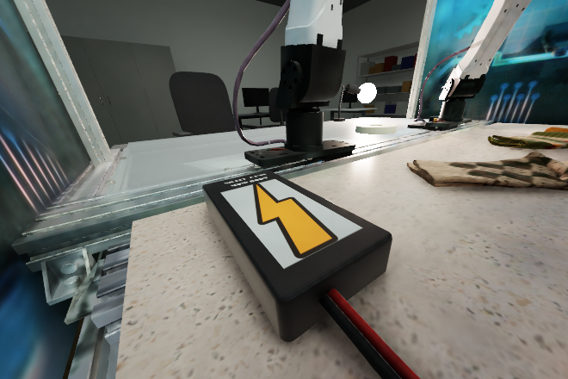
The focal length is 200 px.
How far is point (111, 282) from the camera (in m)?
0.145
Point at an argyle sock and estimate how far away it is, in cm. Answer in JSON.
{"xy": [533, 171], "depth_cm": 22.9}
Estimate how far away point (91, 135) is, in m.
0.384
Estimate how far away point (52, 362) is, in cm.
16.0
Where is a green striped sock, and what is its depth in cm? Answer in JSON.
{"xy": [495, 141], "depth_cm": 40.5}
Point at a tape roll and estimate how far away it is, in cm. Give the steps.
Position in the image: (392, 127)
Endpoints: (355, 128), (396, 128)
Span in the image = 396 - 355 = 41 px
Real span ~ 11.7 cm
Distance from the camera = focal length * real span / span in the image = 200 * 11.7 / 41 = 57.1 cm
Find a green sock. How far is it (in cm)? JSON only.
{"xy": [540, 138], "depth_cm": 39.6}
